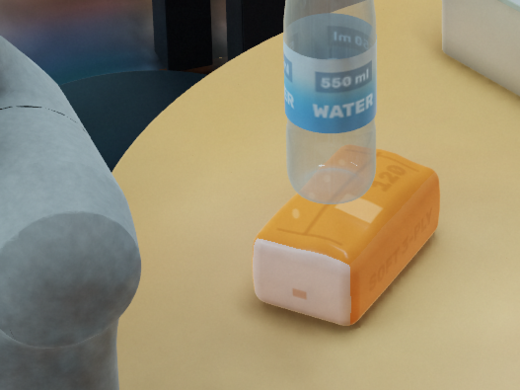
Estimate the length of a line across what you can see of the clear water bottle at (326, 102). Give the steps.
Physical size ≈ 6.8 cm
Edges: (284, 102), (376, 102)
Size in pixels = 376 - 284 = 92 px
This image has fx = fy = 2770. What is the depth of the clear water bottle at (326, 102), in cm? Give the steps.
Depth = focal length · physical size / size in pixels = 2770 · 6.8 / 92 = 204.7 cm
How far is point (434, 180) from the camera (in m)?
2.26
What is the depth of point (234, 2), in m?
3.53
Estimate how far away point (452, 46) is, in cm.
252.2
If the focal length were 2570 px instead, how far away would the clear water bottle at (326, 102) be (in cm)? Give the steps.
Depth = focal length · physical size / size in pixels = 2570 · 6.8 / 92 = 190.0 cm
